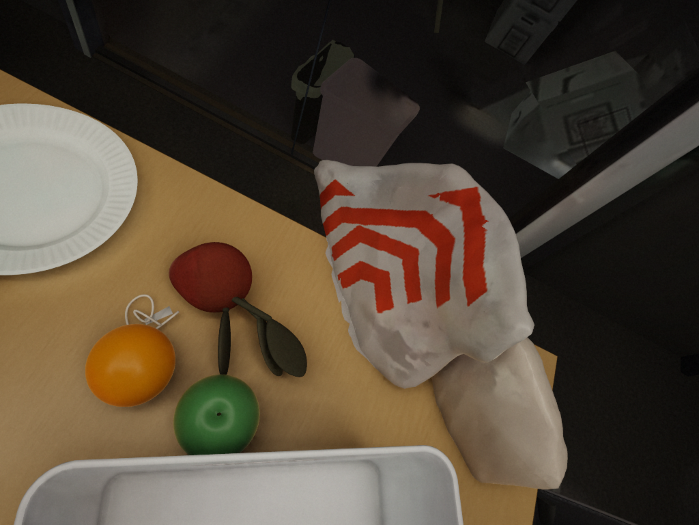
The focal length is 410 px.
I'm trying to figure out if the red fruit at (205, 266) or the green apple at (214, 424) is closer to the camera. Which?
1. the green apple 2. the red fruit
1

Would you say the point at (241, 431) or the white red striped bag at (425, 224) is farther from the camera?
1. the white red striped bag at (425, 224) 2. the point at (241, 431)
1

Which is closest to the camera between the point at (194, 459) and the point at (134, 423)?
1. the point at (194, 459) 2. the point at (134, 423)
1

Verify: the point at (379, 481) has smaller depth from the camera than the orange fruit at (134, 364).
1. No 2. Yes
1

Next: the point at (123, 385) or the point at (163, 182), which is closer to the camera?
1. the point at (163, 182) 2. the point at (123, 385)
2

From where this photo was taken, how far away is the point at (121, 150)?
1. 0.504 m 2. 0.899 m 3. 0.283 m 4. 1.605 m
1

